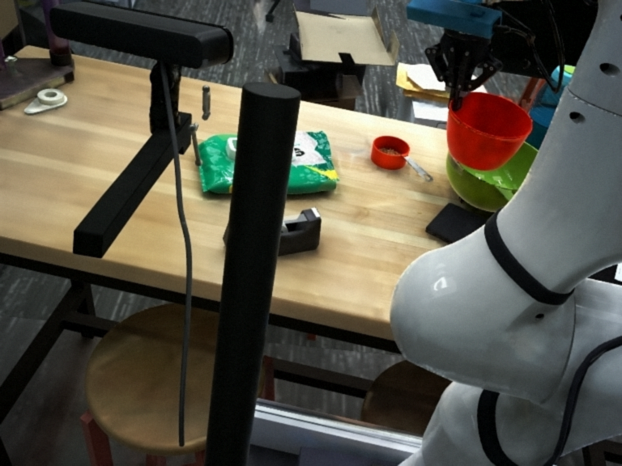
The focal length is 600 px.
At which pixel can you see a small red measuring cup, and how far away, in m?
(389, 154), 1.154 m

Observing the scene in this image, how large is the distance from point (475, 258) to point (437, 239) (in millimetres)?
592

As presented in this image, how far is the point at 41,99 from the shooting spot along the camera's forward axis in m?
1.186

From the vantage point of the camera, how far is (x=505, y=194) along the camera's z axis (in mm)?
1010

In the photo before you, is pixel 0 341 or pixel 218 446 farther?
pixel 0 341

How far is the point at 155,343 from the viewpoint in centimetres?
116.6

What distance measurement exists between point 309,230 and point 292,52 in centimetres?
179.1

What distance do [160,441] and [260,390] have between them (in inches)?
7.82

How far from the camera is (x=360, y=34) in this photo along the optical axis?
8.243ft

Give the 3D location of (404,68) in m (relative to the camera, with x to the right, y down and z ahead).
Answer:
(0.398, -0.702, 2.546)

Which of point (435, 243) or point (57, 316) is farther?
point (57, 316)

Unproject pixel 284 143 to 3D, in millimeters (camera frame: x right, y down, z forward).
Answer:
(-14, -48, 319)

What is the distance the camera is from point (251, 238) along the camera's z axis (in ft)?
1.117

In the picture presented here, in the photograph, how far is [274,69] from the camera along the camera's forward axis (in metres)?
2.716

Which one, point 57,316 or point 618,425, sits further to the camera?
point 57,316

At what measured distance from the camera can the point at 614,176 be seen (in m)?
0.375

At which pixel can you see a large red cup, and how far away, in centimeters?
(500, 135), 103.7 centimeters

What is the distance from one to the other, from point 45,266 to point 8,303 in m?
1.213

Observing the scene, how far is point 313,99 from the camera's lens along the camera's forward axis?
249.0 centimetres
